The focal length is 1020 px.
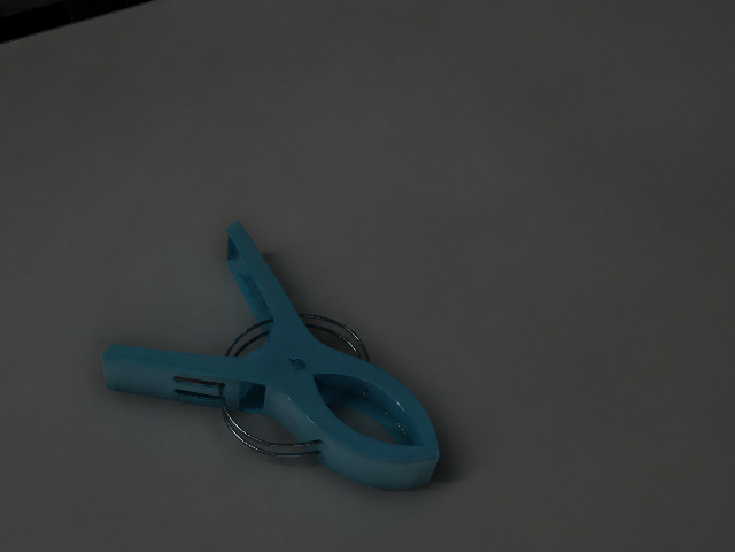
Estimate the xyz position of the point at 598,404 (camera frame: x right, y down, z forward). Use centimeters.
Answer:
(9.1, 5.0, 40.2)

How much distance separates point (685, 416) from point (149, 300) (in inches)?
8.48

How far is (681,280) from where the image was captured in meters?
0.445

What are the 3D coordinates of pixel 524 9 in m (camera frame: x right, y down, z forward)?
(0.083, -0.140, 0.541)

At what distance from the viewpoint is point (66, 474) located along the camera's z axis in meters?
0.355

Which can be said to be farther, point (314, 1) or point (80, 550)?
point (314, 1)

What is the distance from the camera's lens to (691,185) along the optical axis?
0.481 metres

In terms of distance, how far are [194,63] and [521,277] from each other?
0.185m

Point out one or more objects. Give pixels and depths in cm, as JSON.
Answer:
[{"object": "blue plastic clamp", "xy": [293, 380], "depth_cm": 36.2}]

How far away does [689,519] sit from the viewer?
1.238 ft

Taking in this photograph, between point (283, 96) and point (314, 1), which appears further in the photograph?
point (314, 1)

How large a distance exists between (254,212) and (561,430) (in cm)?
15.5

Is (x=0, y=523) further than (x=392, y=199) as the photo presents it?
No

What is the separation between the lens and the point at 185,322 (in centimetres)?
39.8

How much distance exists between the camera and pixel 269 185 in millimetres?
445

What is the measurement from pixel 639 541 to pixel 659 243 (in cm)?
14.4

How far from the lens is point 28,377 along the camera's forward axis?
0.375 meters

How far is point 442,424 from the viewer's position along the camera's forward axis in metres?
0.387
